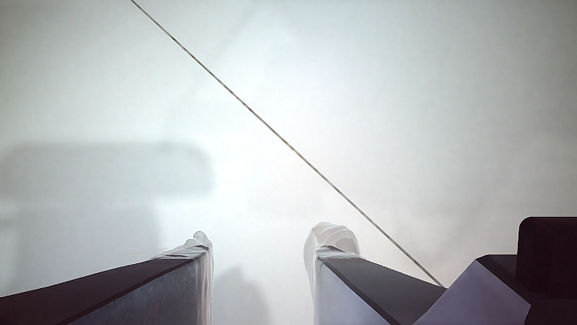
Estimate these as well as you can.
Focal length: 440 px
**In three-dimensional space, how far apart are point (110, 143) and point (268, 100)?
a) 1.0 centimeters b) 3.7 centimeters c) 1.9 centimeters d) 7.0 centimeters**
d)

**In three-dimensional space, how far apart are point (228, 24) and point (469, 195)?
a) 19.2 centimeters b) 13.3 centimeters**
b)

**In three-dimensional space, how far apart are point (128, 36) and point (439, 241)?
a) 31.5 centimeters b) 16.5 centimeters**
b)

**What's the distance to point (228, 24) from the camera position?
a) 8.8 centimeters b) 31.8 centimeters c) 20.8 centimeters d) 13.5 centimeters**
c)

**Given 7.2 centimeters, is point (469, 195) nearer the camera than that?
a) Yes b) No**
b)

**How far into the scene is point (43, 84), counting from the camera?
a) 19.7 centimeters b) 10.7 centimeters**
a)

